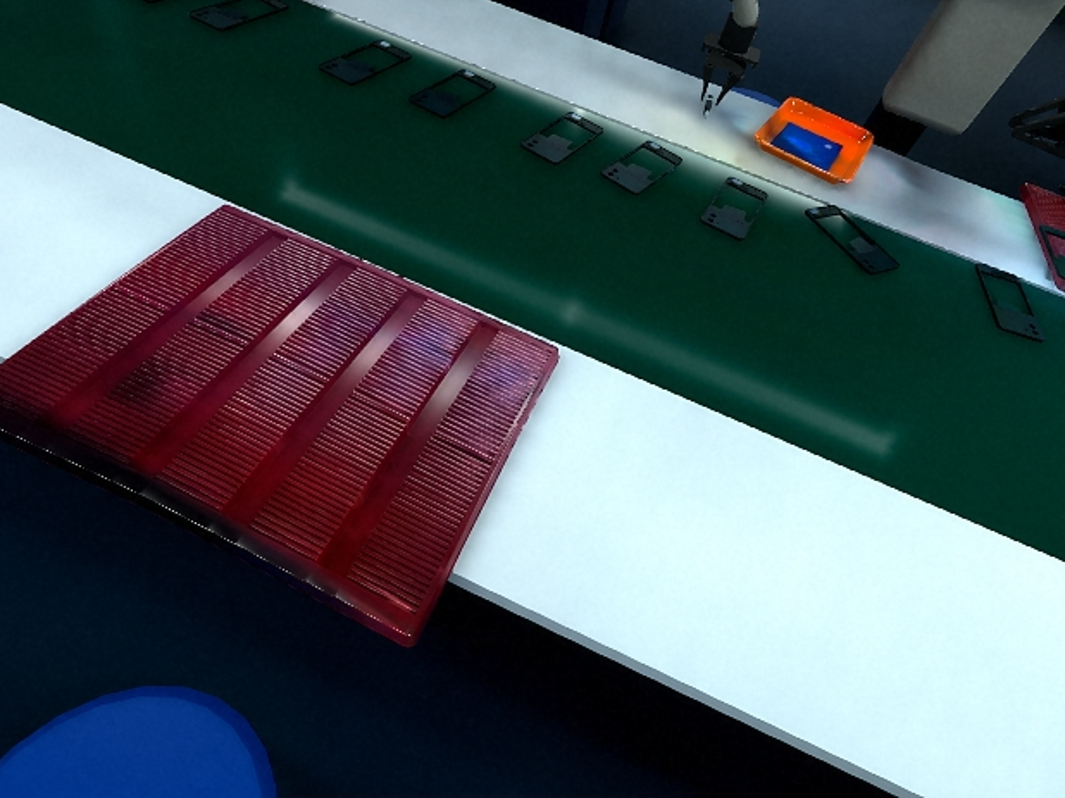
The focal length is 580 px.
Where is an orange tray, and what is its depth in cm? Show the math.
Pixel: (829, 123)
Edges: (770, 118), (861, 162)
Span in pixels = sqrt((861 - 770)^2 + (162 - 118)^2) = 101 px
True span: about 19.0 cm
Distance from the camera = focal length * true span / span in pixels = 580 * 19.0 / 101 = 109.1 cm
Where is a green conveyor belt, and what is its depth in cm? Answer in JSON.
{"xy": [710, 335], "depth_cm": 75.0}
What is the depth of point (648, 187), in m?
0.930
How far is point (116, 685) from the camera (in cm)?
101.5
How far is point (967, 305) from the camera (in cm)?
90.3
